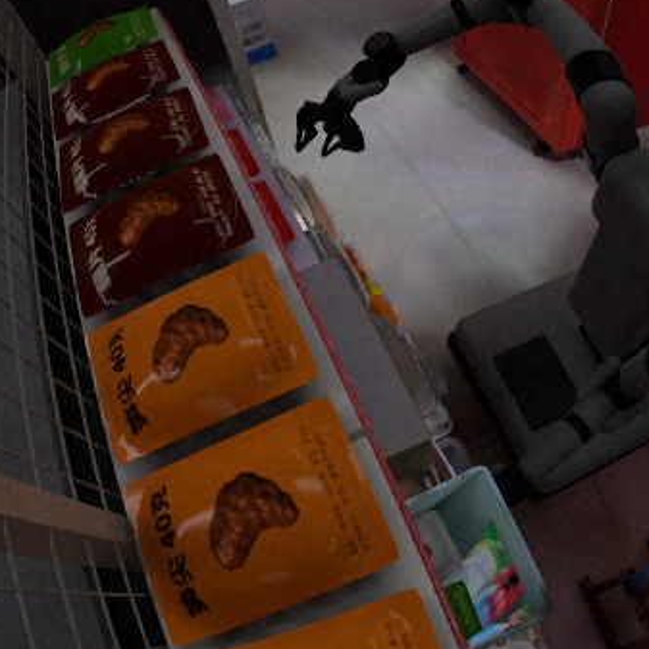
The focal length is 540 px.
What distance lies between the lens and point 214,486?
40.0cm

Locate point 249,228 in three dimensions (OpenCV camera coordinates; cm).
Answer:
(-7.6, -10.0, 54.6)

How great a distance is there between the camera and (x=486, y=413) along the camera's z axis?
4.193 feet

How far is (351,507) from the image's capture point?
15.49 inches

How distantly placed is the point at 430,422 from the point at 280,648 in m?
0.756

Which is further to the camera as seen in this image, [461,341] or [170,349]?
[461,341]

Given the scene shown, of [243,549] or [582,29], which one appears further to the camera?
[582,29]

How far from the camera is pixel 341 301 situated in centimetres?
64.2

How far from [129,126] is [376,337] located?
15.87 inches

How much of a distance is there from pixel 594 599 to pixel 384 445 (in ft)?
3.110

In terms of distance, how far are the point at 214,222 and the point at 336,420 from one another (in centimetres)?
24.3

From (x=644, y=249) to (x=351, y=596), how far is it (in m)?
0.615

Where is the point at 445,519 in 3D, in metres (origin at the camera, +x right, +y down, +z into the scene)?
(0.155, 0.239, 0.631)

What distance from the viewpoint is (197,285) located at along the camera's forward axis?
50.1cm

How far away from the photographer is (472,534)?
59.9 cm

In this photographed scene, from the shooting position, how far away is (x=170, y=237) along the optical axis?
52.8 cm

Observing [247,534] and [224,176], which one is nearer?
[247,534]

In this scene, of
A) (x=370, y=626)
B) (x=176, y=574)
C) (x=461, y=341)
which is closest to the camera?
(x=370, y=626)

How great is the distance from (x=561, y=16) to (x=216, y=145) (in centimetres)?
55.5

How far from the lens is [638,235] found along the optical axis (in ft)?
2.224

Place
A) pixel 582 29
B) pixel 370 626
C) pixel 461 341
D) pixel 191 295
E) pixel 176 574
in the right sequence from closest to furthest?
pixel 370 626, pixel 176 574, pixel 191 295, pixel 582 29, pixel 461 341

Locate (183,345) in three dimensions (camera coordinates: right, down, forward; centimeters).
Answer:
(-12.2, 1.7, 46.0)

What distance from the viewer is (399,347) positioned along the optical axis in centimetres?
93.0
